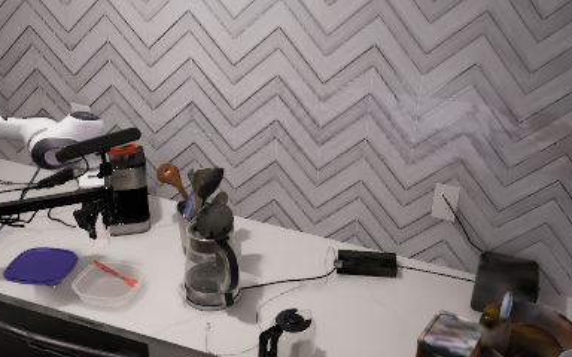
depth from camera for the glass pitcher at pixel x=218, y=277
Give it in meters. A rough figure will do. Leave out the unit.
1.7

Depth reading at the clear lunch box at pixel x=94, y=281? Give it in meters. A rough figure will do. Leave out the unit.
1.9

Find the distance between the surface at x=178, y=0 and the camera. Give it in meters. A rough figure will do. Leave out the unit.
2.0

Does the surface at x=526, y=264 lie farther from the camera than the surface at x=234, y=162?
no

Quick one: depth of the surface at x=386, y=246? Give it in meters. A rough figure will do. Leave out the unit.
2.0

